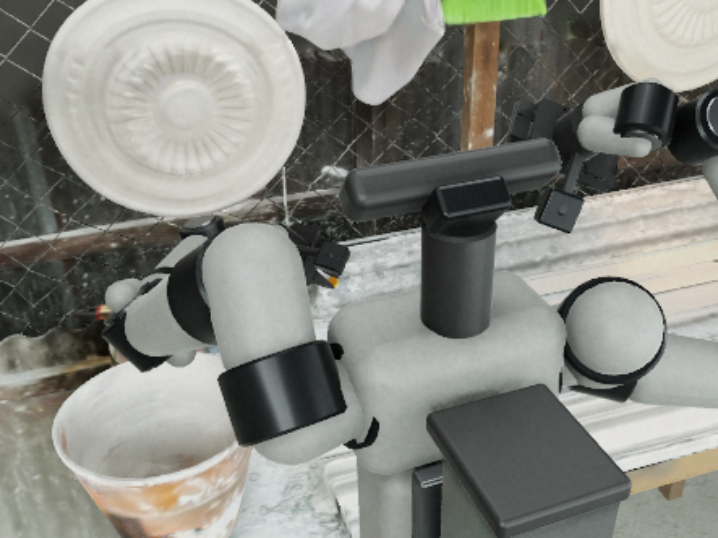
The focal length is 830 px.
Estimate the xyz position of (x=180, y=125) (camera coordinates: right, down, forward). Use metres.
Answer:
(-0.286, -0.231, 1.352)

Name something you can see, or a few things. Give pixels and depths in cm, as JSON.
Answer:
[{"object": "white round ceiling medallion", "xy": [198, 64], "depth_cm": 131.7}]

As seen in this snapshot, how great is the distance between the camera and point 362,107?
1702 mm

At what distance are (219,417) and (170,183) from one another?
0.47m

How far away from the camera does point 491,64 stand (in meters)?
1.49

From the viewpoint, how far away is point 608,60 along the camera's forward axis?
186.7 cm

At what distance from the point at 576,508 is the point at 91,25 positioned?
1027 mm

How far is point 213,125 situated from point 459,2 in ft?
1.50

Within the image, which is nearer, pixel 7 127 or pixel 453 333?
pixel 453 333

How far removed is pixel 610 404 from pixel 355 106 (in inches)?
31.30

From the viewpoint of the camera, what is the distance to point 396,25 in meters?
1.41

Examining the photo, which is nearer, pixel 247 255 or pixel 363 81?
pixel 247 255

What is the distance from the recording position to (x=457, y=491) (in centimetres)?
62.6

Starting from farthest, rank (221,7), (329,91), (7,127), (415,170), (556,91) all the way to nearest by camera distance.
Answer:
(556,91)
(329,91)
(7,127)
(221,7)
(415,170)

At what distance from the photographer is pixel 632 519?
7.015ft

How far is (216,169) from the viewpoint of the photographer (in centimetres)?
144.5

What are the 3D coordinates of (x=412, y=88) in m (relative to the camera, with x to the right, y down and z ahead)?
(0.115, -0.384, 1.766)

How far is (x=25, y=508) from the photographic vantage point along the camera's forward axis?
179.1cm
